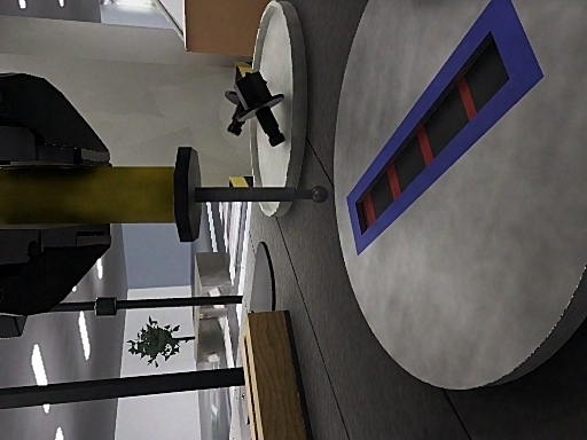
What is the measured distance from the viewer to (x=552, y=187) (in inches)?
3.23

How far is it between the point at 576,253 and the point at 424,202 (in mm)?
48

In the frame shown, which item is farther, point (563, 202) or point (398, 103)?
point (398, 103)

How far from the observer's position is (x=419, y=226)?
0.13 metres

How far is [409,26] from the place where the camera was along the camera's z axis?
0.421 feet

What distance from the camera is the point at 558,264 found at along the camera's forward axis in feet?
0.27

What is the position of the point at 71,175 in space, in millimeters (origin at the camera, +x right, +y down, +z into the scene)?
(-68, -14, 141)

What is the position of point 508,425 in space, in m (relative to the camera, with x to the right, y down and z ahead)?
(0.050, 0.048, 0.106)

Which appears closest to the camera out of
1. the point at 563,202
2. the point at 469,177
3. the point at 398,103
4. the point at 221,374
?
the point at 563,202

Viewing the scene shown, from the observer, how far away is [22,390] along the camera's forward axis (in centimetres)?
40.0

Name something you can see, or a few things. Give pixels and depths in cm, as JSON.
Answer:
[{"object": "probe", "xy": [159, 190], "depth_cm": 14.1}]

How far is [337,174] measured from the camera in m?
0.19

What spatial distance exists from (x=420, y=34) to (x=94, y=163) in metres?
0.10

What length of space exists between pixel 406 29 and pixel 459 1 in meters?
0.03

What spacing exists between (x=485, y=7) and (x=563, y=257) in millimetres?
55

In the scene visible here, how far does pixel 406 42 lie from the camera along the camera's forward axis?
0.13 metres

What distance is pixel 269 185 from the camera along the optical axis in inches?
13.32

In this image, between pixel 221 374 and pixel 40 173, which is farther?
pixel 221 374
